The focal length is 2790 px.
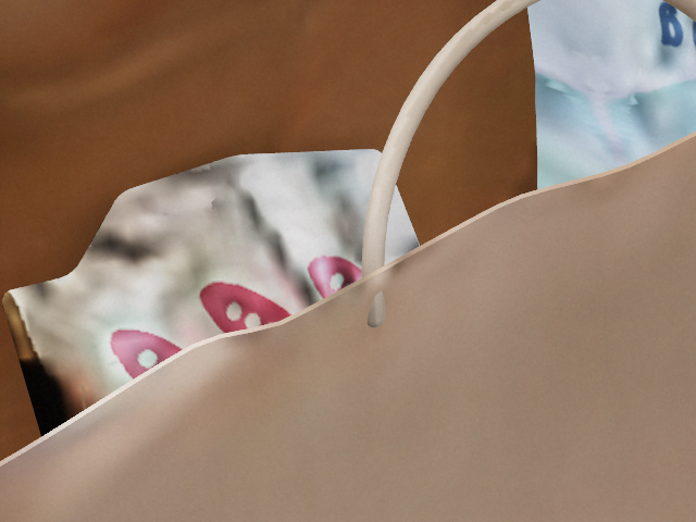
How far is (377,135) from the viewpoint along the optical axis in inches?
24.46

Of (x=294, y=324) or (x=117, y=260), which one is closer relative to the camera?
(x=294, y=324)

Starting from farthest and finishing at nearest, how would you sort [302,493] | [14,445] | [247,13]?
1. [14,445]
2. [247,13]
3. [302,493]

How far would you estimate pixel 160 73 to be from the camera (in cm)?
56.4

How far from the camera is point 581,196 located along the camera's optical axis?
40.4cm

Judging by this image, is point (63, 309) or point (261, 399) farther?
point (63, 309)

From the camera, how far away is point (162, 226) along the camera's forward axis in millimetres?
584

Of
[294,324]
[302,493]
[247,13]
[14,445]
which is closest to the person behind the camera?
[294,324]

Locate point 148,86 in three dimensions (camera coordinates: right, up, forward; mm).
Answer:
(-40, 35, 565)

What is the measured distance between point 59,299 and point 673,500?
15.8 cm

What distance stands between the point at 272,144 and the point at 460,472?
0.178m

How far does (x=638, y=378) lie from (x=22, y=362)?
0.578 feet

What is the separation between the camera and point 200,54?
1.858ft

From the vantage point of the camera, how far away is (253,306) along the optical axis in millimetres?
587

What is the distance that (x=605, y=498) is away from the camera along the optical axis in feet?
1.520

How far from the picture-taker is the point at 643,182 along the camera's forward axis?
408mm

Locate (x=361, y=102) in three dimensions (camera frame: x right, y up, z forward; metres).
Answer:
(0.003, 0.035, 0.611)

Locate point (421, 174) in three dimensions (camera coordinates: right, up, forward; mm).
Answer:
(17, 20, 639)

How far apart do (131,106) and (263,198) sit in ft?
0.142

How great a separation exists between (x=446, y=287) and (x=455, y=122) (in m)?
0.231

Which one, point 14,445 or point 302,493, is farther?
point 14,445

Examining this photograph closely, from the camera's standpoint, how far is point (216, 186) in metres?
0.591

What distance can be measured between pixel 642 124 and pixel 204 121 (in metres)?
0.091
